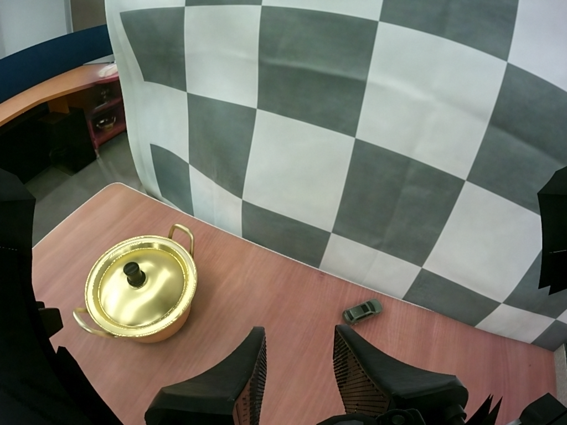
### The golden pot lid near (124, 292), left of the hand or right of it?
Left

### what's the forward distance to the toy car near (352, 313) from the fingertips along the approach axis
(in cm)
24.0 cm

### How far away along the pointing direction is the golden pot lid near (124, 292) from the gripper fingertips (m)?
0.182 m

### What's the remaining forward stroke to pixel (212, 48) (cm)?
28.5 cm

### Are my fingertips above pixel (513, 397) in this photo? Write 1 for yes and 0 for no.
1

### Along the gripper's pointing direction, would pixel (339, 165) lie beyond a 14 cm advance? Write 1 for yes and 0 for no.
1

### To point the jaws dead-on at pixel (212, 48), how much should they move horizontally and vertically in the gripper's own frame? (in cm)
11.9 cm left and 28.3 cm up

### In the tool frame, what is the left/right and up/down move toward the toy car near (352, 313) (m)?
0.094 m right and 0.120 m down

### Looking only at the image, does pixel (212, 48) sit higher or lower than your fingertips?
Higher

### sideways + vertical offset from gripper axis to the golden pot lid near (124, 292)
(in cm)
21.8 cm left and 7.0 cm down

